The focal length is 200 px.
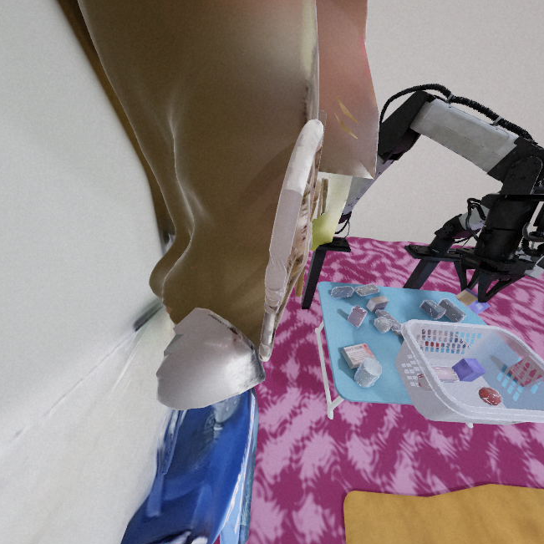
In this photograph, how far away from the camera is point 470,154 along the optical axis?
36.5 centimetres

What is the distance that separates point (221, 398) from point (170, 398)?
41mm

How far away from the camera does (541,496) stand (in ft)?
1.639

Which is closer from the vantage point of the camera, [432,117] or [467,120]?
[467,120]

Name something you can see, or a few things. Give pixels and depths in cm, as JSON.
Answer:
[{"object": "blue shopping bag", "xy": [221, 441], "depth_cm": 40.0}, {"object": "purple box", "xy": [473, 305], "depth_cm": 42.0}, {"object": "pale wrapped cylinder", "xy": [367, 379], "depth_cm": 43.9}]

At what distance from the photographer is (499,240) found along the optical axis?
0.362m

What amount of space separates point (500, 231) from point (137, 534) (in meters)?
0.758

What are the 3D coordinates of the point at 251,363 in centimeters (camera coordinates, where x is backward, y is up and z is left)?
(-17.5, -8.2, 1.8)

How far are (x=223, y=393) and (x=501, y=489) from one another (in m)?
0.875

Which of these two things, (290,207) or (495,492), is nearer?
(290,207)

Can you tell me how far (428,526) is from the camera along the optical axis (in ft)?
1.476

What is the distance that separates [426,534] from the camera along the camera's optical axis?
441 millimetres

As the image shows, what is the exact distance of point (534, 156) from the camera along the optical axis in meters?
0.305

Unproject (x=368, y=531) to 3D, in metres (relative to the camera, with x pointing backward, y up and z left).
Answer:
(-0.441, -0.591, -0.217)

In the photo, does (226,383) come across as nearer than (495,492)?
Yes

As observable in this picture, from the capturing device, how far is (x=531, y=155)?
12.08 inches

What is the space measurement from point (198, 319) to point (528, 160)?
1.728ft

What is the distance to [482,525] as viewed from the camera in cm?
45.6
